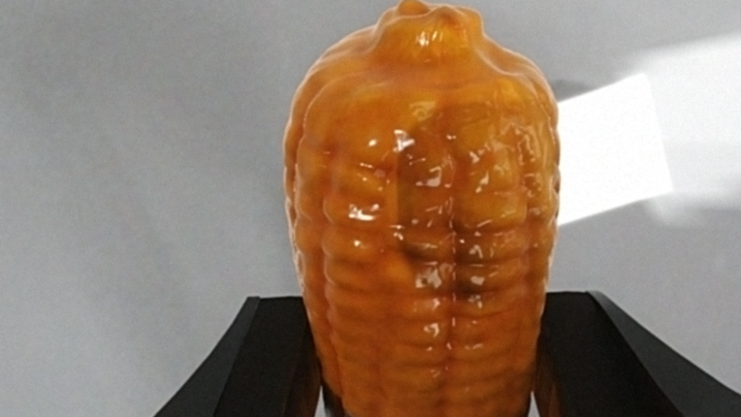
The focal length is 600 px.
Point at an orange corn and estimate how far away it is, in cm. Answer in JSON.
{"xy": [419, 248], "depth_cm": 7.6}
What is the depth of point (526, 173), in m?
0.08
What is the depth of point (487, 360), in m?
0.09
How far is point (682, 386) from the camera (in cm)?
8.2
